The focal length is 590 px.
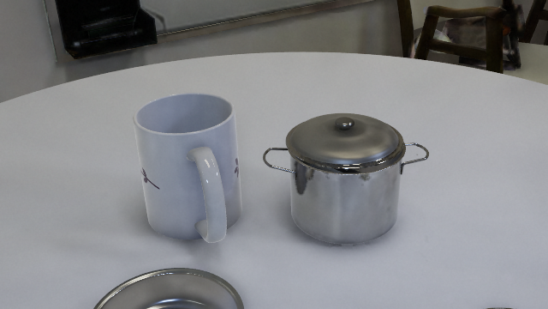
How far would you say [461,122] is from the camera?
665 millimetres

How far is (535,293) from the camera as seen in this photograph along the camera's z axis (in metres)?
0.42

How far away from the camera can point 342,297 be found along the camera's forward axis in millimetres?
423

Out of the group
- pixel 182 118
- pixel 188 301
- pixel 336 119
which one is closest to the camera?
pixel 188 301

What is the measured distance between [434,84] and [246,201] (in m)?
0.35

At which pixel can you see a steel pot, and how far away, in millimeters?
[368,198], 453 millimeters

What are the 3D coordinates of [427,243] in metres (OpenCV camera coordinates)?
(0.123, 0.071, 0.474)

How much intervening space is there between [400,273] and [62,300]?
0.25m

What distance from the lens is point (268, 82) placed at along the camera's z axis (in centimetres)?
78.6

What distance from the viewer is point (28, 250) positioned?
48.2 centimetres

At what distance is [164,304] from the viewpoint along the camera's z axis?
419 millimetres

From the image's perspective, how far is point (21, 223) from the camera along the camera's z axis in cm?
51.6

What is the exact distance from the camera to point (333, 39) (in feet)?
6.22

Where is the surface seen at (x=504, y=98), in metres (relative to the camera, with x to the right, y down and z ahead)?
(0.279, -0.068, 0.719)

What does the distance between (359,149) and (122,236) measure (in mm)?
208

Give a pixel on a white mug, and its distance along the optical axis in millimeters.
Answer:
[174, 193], 466 millimeters

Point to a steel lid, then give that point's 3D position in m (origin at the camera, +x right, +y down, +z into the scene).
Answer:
[311, 142], at (0.029, -0.010, 0.467)

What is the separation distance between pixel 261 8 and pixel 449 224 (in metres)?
1.31

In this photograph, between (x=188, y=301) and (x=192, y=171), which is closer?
(x=188, y=301)

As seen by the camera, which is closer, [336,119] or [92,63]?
[336,119]
